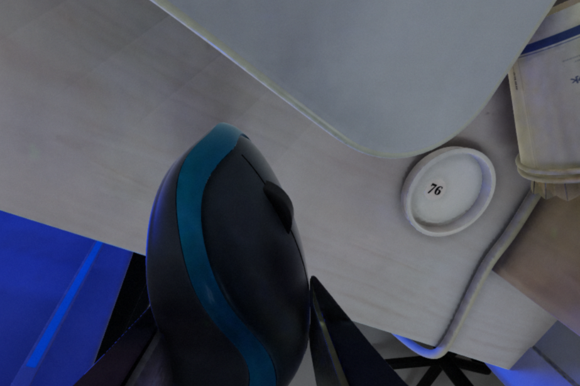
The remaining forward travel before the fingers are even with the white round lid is 128 millimeters.
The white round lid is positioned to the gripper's right.
